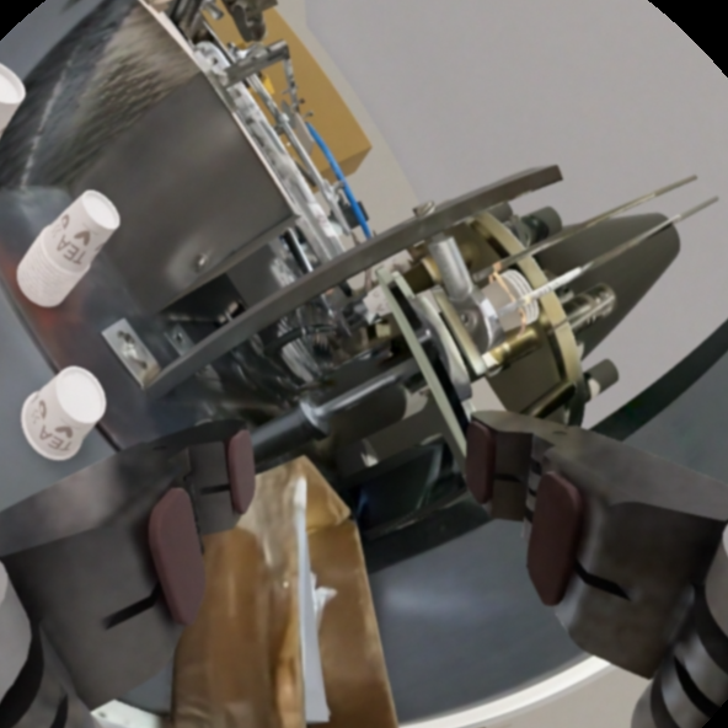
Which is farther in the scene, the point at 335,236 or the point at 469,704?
the point at 335,236

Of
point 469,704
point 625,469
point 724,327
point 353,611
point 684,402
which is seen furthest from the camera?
point 724,327

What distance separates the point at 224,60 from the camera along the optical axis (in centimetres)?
28.6

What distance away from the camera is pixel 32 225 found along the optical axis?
0.164m

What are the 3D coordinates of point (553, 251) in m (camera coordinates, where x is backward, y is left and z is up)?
(-0.463, -0.302, 0.183)

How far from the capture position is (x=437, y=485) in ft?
1.598

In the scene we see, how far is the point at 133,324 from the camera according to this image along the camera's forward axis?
0.859 ft

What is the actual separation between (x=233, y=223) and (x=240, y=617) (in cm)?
30.2

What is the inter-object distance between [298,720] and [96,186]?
1.422ft

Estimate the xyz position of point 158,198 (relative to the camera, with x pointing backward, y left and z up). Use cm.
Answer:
(-24.9, 18.8, 15.8)

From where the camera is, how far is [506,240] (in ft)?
1.218

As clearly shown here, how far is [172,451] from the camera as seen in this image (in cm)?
8.3

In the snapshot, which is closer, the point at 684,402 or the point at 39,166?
the point at 39,166

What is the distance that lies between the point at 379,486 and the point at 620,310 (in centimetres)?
51.5

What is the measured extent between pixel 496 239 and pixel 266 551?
40.1 cm

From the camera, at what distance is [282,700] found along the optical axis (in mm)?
94

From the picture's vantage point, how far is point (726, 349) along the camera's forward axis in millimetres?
278
